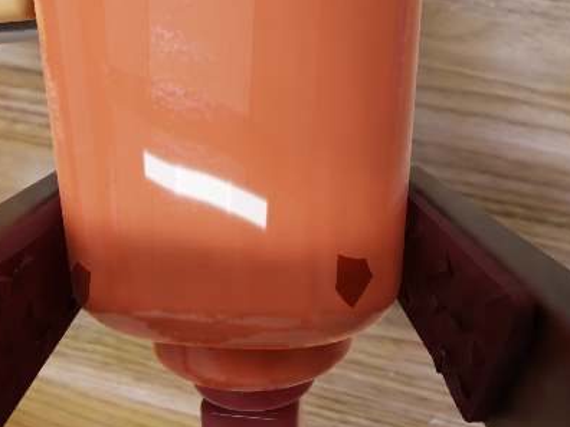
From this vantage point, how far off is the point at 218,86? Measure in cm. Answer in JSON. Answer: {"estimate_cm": 4}
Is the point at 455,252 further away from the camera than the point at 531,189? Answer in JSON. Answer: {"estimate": false}
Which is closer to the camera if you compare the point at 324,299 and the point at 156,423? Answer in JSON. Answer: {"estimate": "point at 324,299"}
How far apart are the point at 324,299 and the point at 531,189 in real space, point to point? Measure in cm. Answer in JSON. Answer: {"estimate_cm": 16}
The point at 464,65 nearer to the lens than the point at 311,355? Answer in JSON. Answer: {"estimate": false}
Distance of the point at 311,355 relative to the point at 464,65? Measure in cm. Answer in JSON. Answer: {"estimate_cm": 15}
